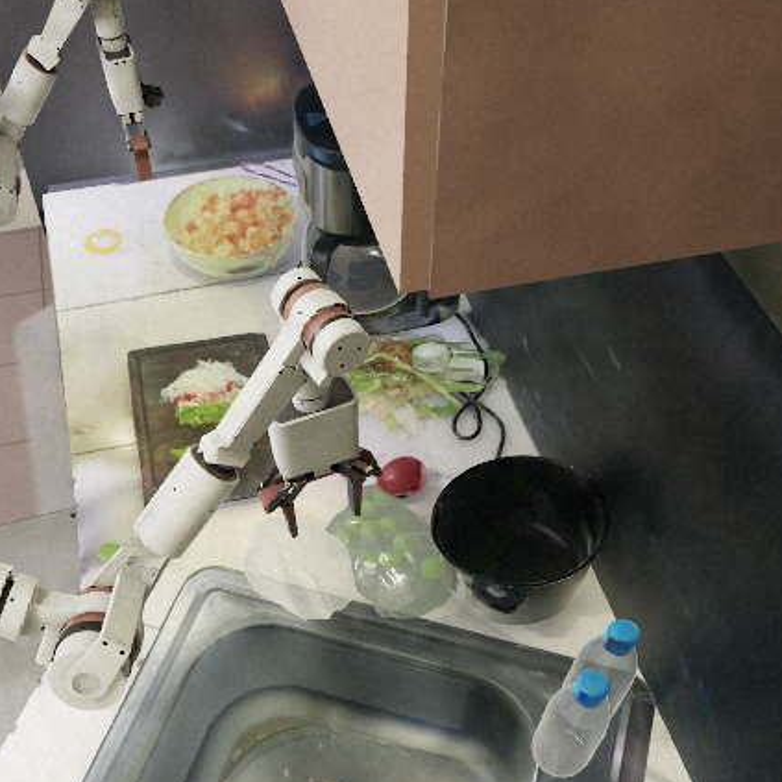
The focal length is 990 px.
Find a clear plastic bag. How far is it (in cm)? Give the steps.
Location: (311, 577)
Edge pixels: (253, 544), (352, 594)
Size in the image = √((352 − 253)² + (594 − 544)²) = 111 px
Physical size ≈ 13.4 cm
Distance = focal length × physical size ÷ size in the image = 990 × 13.4 ÷ 111 = 119.5 cm
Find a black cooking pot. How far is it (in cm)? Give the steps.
Location: (525, 551)
Edge pixels: (475, 613), (552, 458)
Size in the image = √((552 − 475)² + (613 − 458)²) = 173 px
Physical size ≈ 21.3 cm
Distance = focal length × physical size ÷ size in the image = 990 × 21.3 ÷ 173 = 121.9 cm
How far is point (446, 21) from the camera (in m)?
0.470
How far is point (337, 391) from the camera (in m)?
0.953
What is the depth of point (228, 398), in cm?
140.6
